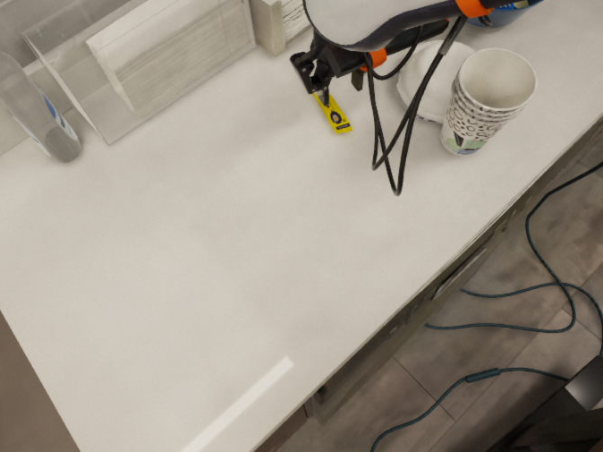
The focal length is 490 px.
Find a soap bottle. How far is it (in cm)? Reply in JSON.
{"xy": [21, 108], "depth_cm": 64.9}
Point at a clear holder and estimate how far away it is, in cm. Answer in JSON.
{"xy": [122, 104], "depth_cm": 73.6}
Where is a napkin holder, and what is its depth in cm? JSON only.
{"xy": [272, 26], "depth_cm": 76.4}
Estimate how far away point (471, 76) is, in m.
0.632
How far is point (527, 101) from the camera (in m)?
0.562
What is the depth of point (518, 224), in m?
1.538
